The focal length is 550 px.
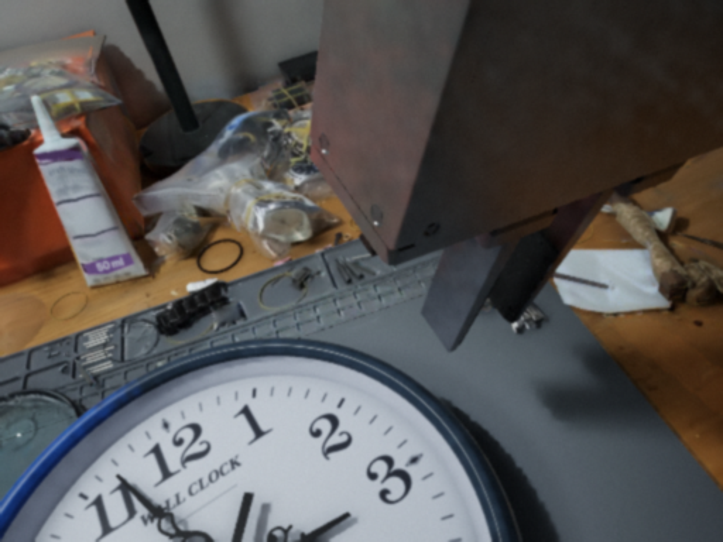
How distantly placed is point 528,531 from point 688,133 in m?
0.190

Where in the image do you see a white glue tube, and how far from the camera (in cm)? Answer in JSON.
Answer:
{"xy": [108, 260], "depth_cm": 41.3}

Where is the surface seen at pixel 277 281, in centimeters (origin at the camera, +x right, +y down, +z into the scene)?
(-6.1, 0.8, 40.0)

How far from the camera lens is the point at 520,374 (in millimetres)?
318

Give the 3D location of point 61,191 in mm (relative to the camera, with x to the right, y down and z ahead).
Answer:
(-205, -55, 379)

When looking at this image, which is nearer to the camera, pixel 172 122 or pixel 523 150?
pixel 523 150

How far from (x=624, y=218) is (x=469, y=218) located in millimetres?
280

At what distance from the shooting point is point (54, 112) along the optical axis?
398 millimetres

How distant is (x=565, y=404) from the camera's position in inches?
11.86

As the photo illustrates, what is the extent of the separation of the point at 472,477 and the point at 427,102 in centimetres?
19.3

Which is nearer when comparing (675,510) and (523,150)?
(523,150)

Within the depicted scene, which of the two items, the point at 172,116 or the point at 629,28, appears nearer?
the point at 629,28

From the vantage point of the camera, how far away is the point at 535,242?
0.224 metres

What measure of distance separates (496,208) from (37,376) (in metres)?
0.359

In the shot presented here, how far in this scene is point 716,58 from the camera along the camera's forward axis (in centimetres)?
13.6

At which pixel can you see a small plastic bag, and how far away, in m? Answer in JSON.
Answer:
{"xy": [165, 243], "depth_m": 0.418}

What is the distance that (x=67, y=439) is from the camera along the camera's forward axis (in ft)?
0.943

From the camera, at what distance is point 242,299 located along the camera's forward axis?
39.5cm

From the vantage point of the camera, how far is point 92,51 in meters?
0.487
